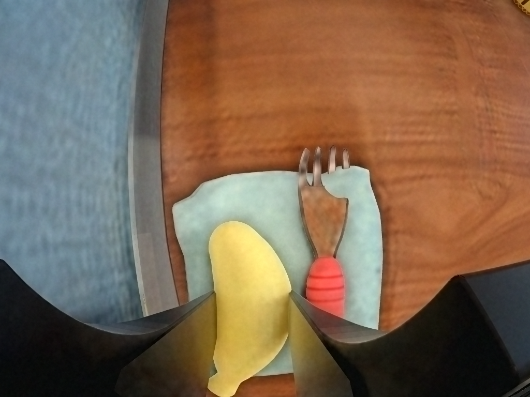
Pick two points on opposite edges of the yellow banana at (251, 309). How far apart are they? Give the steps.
Actual size ≈ 3.2 cm
Opposite edges: (216, 309), (288, 309)
Size in the image = 288 - 216 = 72 px
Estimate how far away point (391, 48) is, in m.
0.137
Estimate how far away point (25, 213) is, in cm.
6.0
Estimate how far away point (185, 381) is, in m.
0.066
